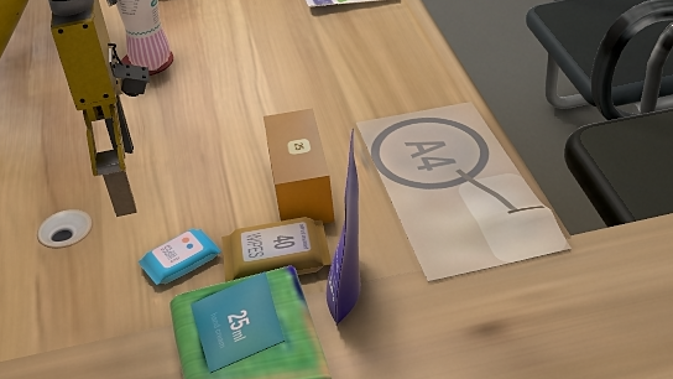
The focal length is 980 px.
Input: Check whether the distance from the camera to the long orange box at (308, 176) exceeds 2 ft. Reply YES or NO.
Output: YES
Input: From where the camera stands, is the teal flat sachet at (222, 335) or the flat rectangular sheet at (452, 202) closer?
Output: The teal flat sachet
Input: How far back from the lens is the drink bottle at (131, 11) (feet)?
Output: 4.9 ft
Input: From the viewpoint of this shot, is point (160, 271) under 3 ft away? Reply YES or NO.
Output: NO
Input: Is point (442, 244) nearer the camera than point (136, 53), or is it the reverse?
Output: Point (442, 244)
